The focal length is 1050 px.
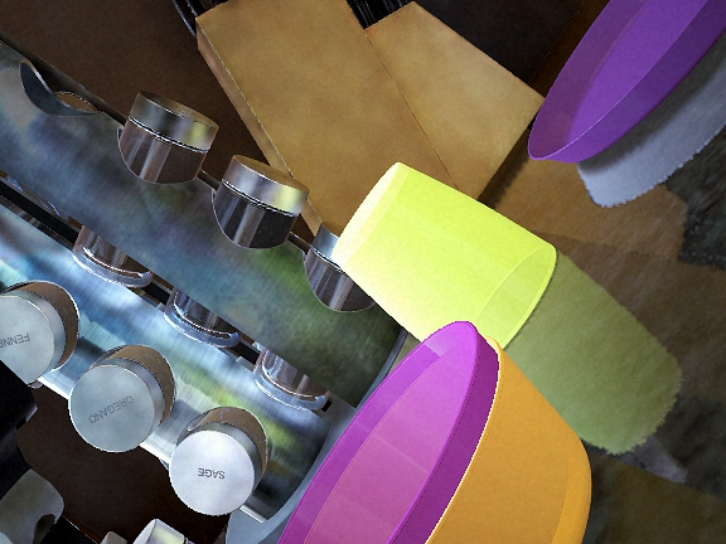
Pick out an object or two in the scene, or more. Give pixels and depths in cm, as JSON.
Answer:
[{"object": "lime green cup", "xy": [499, 280], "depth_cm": 46.5}, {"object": "pink bowl", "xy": [395, 491], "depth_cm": 37.9}, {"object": "purple plate", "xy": [600, 71], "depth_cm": 61.7}, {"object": "spice jar", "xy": [228, 472], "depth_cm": 50.6}]

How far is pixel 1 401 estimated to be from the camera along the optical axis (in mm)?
215

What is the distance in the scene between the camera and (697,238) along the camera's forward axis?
0.36 metres

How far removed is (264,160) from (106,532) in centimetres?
30.4

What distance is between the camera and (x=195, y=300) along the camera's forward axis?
1.692ft

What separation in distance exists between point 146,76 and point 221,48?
14.4 cm

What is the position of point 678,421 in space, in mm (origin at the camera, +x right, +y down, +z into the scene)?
(88, 42, 293)

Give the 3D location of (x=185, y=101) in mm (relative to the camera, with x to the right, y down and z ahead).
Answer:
(-133, -128, 786)

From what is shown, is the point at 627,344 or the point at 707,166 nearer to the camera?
the point at 627,344

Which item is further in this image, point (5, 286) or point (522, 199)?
point (522, 199)

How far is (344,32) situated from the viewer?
66.7 centimetres

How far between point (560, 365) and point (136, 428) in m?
0.21

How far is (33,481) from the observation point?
0.23 metres

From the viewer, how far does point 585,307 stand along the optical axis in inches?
16.20

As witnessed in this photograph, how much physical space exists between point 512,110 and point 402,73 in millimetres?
76

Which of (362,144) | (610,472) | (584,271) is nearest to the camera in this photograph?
(610,472)

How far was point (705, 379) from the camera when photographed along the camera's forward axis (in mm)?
295

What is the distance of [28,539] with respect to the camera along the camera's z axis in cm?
21.9
